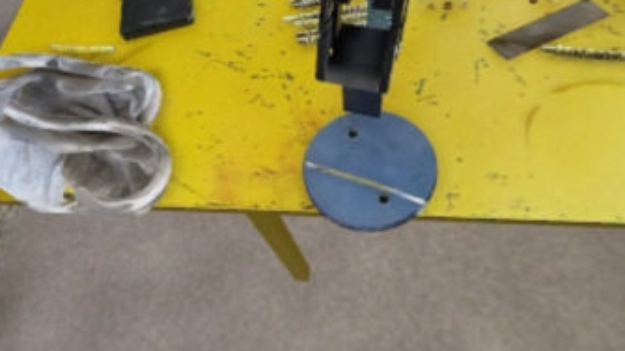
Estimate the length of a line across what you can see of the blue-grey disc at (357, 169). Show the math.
True size ≈ 8.7 cm
Edges: (302, 169), (436, 169)
Apparent size = 436 − 302 = 134 px
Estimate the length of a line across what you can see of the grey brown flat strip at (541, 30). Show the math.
True size ≈ 7.8 cm
Edges: (496, 51), (598, 6)
Apparent size = √((598 − 496)² + (51 − 6)²) = 111 px
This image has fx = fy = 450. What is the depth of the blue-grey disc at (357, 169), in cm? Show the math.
Distance = focal length × true size ÷ apparent size = 450 × 8.7 ÷ 134 = 29.2 cm
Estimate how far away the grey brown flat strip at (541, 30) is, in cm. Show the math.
Distance = focal length × true size ÷ apparent size = 450 × 7.8 ÷ 111 = 31.6 cm
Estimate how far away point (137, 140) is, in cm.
35.4
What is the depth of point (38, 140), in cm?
34.9
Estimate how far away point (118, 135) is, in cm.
36.1
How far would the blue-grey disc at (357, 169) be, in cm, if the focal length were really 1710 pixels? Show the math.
Distance = focal length × true size ÷ apparent size = 1710 × 8.7 ÷ 134 = 111.0 cm
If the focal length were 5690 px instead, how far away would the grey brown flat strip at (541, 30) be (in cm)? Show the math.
Distance = focal length × true size ÷ apparent size = 5690 × 7.8 ÷ 111 = 399.8 cm
